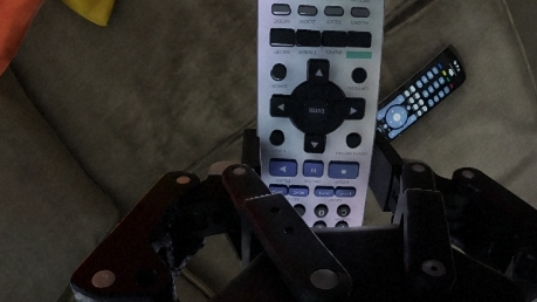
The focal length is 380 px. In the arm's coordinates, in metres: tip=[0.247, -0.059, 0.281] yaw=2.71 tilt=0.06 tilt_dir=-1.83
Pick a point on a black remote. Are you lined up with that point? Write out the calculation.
Black remote: pixel (403, 117)
Where the gripper would land: (277, 57)
Gap right in the image ≈ 0.144 m
Gap up in the image ≈ -0.058 m
Image right, in the arm's axes = (cos(yaw), sin(yaw)) = (cos(2.71), sin(2.71)) = (-0.908, 0.418)
Image up, in the arm's axes = (-sin(yaw), cos(yaw)) = (-0.418, -0.908)
Move = gap right · image right + gap up · image up = 0.144 · (-0.908, 0.418) + (-0.058) · (-0.418, -0.908) = (-0.107, 0.113) m
New position = tip + move = (0.247, -0.059) + (-0.107, 0.113) = (0.140, 0.054) m
Distance to move = √((-0.107)² + 0.113²) = 0.156 m
Lined up (within 0.02 m)? 0.156 ≥ 0.02, so no
